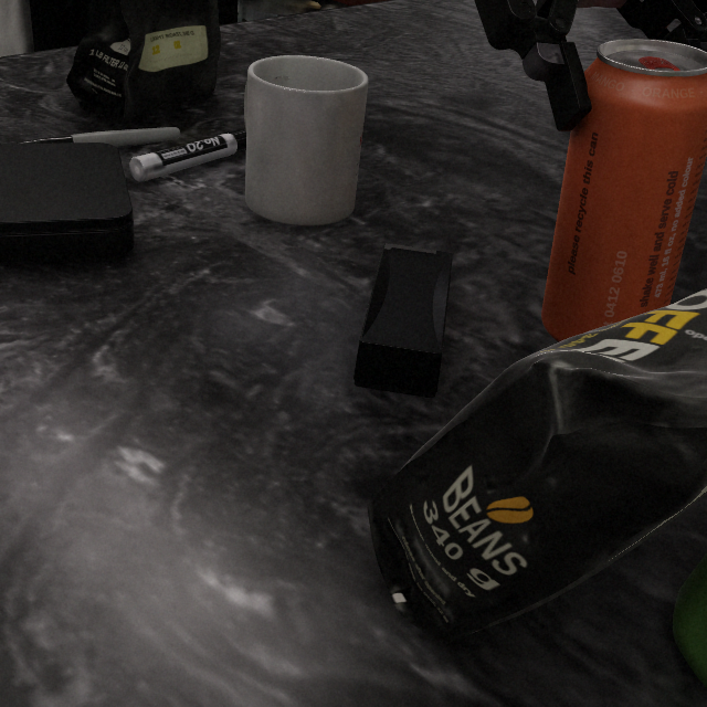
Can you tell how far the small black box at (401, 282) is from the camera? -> approximately 54 centimetres
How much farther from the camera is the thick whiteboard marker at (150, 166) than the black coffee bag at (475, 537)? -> approximately 37 centimetres
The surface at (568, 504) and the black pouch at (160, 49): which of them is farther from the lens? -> the black pouch at (160, 49)
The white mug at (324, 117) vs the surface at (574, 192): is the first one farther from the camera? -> yes
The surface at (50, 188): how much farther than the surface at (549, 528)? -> approximately 31 centimetres
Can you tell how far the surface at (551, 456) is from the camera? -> approximately 28 centimetres
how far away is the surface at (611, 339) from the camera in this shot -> approximately 31 centimetres
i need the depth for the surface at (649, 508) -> approximately 26 centimetres
